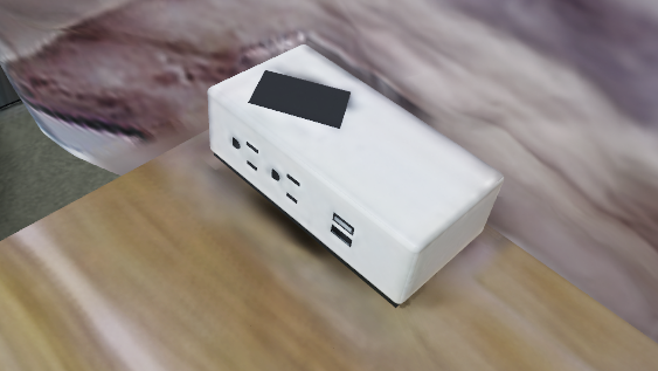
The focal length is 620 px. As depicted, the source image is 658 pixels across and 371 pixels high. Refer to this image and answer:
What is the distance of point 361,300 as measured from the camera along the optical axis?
294mm

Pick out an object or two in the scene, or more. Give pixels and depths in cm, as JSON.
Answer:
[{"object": "white box", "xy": [401, 187], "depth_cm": 28.1}]

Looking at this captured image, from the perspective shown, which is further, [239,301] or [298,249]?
[298,249]

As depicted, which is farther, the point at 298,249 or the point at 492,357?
the point at 298,249

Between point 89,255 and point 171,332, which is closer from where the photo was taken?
point 171,332

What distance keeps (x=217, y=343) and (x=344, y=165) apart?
0.10 m

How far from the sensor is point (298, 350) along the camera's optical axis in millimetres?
274

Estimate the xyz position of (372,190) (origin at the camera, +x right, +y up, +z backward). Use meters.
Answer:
(0.019, -0.002, -0.279)

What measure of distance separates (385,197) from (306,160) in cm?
4.0

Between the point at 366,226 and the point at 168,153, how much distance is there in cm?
13.4

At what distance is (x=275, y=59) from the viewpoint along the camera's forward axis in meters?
0.34

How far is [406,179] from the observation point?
285mm

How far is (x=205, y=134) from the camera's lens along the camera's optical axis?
1.189 ft

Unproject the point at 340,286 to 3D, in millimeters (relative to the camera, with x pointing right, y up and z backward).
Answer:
(6, -48, -298)

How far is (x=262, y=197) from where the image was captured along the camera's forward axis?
333 millimetres

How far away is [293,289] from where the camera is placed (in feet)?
0.97

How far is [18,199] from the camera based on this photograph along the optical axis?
1.43m

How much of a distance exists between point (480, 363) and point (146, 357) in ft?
0.48
